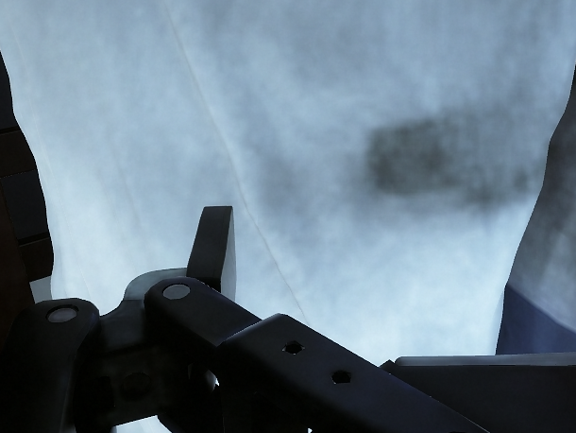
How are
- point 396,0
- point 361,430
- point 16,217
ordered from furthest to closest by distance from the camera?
point 16,217, point 396,0, point 361,430

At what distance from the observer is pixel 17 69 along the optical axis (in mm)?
322

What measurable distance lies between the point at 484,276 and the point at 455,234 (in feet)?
0.078

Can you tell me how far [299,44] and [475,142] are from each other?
0.052 metres

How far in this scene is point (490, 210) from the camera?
7.20 inches

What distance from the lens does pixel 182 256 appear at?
8.71 inches

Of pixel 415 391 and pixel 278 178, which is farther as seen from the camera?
pixel 278 178

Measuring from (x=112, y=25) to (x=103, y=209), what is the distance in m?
0.109

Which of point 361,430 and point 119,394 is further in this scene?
point 119,394

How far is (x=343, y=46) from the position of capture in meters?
0.157

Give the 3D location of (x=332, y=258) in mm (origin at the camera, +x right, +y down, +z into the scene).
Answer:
(13, 12, 191)

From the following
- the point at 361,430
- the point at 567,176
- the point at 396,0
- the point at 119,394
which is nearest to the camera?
the point at 361,430

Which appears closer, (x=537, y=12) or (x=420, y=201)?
(x=537, y=12)

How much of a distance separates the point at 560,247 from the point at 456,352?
0.047 m

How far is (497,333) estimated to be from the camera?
231mm

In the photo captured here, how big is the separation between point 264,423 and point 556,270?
0.481 ft

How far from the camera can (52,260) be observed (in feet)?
1.902

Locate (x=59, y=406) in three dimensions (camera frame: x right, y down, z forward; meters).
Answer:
(-0.031, 0.025, 0.087)

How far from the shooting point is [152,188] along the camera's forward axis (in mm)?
215

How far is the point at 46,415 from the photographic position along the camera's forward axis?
8.5 cm

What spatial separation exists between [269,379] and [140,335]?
3.3 cm

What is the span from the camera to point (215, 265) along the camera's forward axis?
12.6 cm

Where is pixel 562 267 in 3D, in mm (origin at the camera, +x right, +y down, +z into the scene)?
(87, 16, 209)
